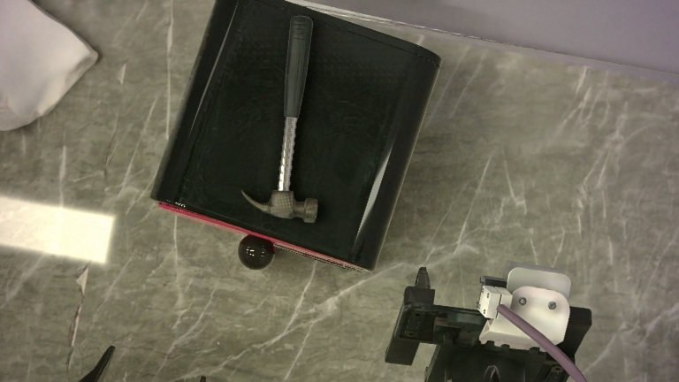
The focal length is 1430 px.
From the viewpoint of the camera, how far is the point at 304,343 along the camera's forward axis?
1.351 metres

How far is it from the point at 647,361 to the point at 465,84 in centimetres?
31.7

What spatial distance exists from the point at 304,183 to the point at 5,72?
0.330 m

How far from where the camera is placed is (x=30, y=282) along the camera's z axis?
4.397ft

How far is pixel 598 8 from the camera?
1.195 meters

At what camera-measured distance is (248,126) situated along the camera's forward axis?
3.852ft

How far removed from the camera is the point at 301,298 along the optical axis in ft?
4.441

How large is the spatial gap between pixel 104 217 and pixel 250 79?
254mm

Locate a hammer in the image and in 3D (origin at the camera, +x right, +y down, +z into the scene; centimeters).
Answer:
[294, 79], at (-3.6, -9.1, 116.0)

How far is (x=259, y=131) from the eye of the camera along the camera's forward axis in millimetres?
1174

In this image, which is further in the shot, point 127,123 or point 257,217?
point 127,123

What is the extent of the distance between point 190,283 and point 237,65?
0.262 metres

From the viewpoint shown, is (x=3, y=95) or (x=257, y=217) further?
(x=3, y=95)

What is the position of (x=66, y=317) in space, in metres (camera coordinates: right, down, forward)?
(-0.255, 0.118, 1.340)

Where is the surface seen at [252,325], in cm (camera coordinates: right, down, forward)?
(-8.2, 12.7, 134.9)

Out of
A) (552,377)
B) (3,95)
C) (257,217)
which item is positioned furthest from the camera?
(3,95)

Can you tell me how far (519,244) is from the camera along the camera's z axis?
53.88 inches

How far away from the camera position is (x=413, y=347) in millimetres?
1049
